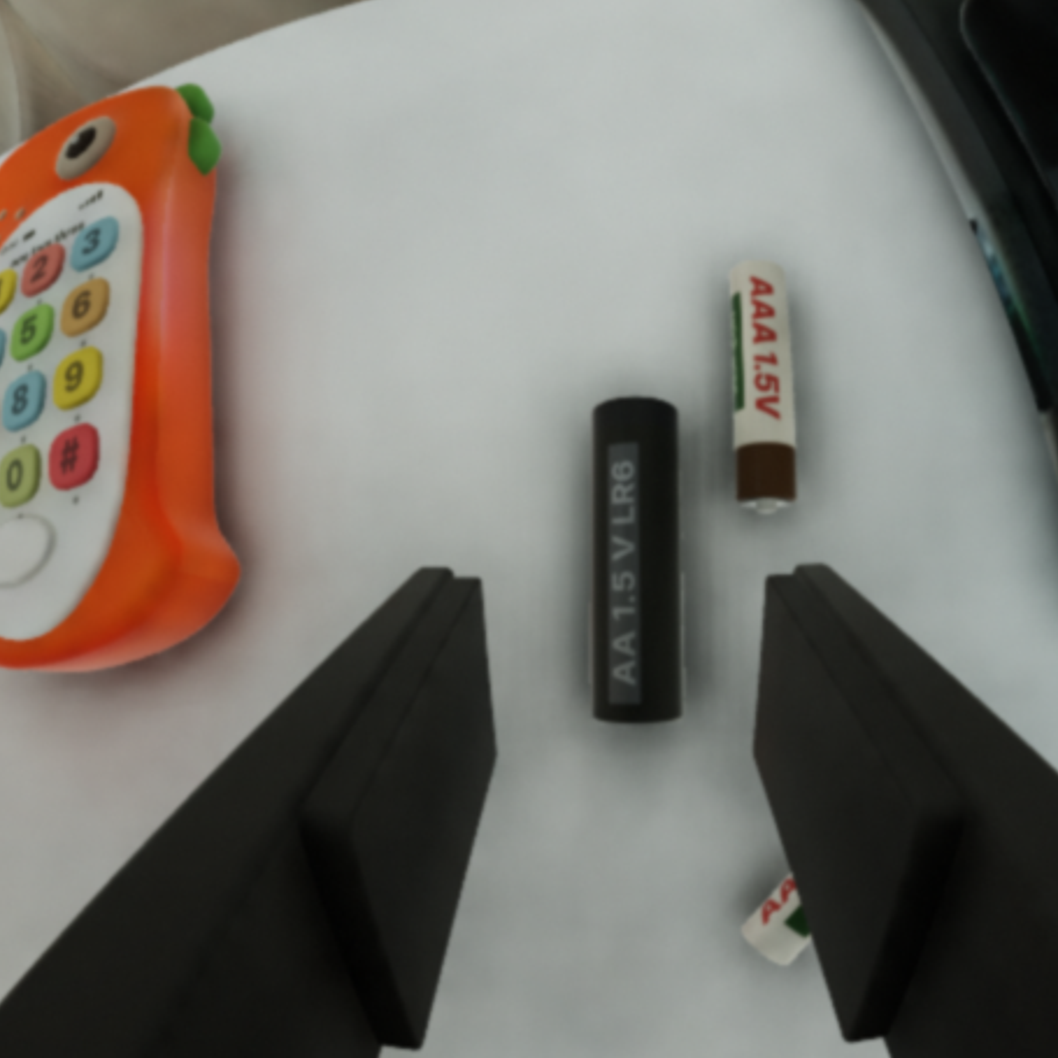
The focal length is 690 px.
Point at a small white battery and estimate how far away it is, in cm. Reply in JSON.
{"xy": [763, 417], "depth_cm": 10.8}
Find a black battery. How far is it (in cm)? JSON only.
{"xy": [645, 680], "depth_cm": 9.5}
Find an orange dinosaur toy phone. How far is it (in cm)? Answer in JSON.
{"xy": [68, 505], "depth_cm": 8.8}
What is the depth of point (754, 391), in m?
0.110
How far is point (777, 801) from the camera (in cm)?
6.2
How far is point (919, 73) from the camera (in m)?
0.129
